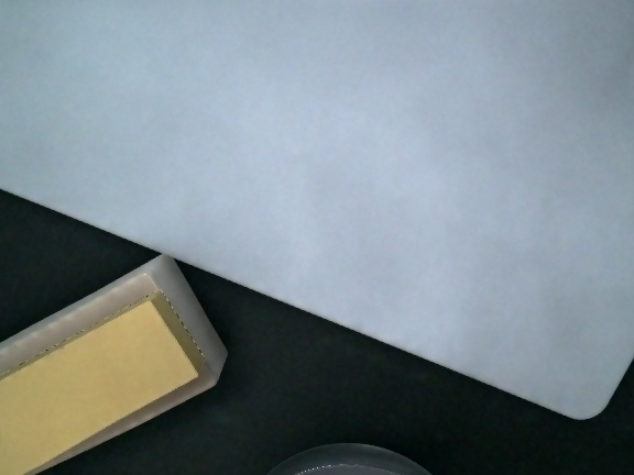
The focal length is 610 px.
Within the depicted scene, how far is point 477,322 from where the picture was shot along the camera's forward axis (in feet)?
0.610

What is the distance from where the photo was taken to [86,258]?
194 mm

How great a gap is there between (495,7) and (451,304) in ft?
0.282

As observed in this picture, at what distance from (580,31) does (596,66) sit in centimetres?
1.1

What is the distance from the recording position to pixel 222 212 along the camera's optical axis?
0.182 meters

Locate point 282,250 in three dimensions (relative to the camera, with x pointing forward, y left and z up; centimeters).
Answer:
(18.3, 1.0, -0.4)

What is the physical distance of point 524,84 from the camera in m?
0.170

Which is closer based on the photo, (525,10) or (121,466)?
(525,10)

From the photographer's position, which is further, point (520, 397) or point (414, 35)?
point (520, 397)

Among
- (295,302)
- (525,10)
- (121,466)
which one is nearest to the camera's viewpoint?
(525,10)

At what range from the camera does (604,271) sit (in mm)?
181

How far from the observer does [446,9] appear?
0.167 m

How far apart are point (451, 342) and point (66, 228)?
125mm

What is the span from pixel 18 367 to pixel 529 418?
0.158 meters

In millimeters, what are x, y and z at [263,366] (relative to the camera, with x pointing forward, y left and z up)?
(200, 17, -42)

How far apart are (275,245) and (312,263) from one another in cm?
1.2

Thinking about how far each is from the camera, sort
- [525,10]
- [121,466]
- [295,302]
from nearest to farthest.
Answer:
[525,10] < [295,302] < [121,466]

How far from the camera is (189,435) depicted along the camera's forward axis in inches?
8.14

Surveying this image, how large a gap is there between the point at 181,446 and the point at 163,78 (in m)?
0.121

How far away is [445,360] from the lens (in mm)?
189

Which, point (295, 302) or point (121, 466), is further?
point (121, 466)

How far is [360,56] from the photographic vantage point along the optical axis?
17.0cm

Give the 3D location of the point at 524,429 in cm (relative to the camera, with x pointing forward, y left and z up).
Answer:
(20.2, -6.9, -6.4)
